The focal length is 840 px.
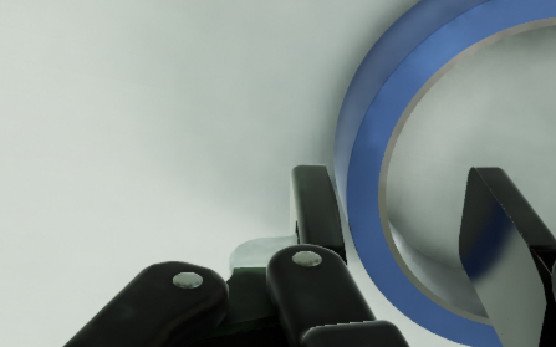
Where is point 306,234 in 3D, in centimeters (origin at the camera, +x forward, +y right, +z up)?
(14.1, 0.5, -1.0)

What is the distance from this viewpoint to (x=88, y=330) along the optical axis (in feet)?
0.36

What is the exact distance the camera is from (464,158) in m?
0.22

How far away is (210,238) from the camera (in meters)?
0.23

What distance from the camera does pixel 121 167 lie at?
21.7 centimetres

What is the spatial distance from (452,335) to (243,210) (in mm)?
62

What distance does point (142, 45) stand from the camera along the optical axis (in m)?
0.20

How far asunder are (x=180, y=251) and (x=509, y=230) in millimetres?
105

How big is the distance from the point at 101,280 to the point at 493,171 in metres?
0.12

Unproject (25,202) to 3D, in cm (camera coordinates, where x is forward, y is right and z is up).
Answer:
(21.9, -6.7, -0.8)

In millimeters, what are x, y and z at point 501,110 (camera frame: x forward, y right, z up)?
(217, 57, 16)

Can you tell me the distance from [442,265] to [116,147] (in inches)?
3.70

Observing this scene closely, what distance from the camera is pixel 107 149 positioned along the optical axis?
0.704ft

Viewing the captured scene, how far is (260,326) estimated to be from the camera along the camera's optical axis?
4.83 inches

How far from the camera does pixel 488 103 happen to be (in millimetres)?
217

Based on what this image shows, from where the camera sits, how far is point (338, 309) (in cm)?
11.6
